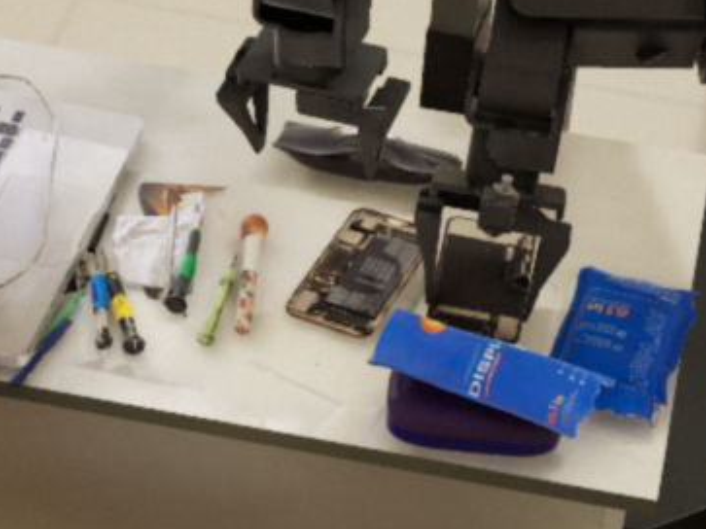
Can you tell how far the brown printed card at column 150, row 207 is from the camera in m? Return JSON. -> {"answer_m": 2.25}
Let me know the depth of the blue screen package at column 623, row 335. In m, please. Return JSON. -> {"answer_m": 2.13}
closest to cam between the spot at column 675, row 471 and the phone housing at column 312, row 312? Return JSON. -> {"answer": "phone housing at column 312, row 312"}
